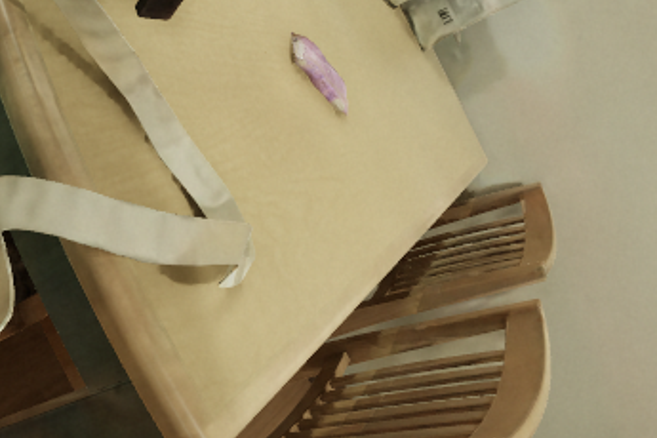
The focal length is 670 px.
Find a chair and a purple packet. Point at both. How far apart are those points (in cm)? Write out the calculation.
Chair: pixel (440, 277), depth ≈ 135.3 cm
Purple packet: pixel (328, 77), depth ≈ 84.6 cm
Gap in the image plane ≈ 37.1 cm
Depth gap = 135.3 - 84.6 = 50.7 cm
Total distance = √(gap in the image plane² + depth gap²) = √(37.1² + 50.7²) = 62.8 cm
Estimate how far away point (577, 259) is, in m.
1.660
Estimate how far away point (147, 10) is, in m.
0.323
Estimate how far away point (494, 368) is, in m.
0.911
